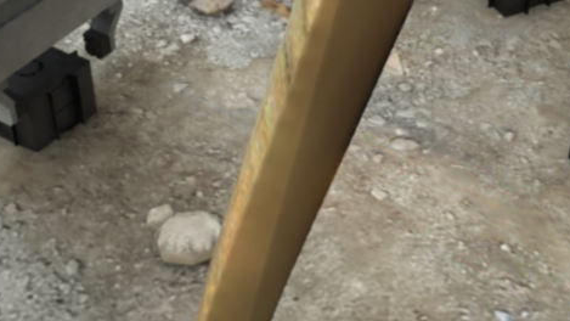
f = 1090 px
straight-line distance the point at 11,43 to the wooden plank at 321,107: 37.8 centimeters
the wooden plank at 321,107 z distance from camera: 37.1 centimeters
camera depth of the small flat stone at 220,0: 94.4 centimeters
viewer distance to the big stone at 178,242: 69.4 centimeters
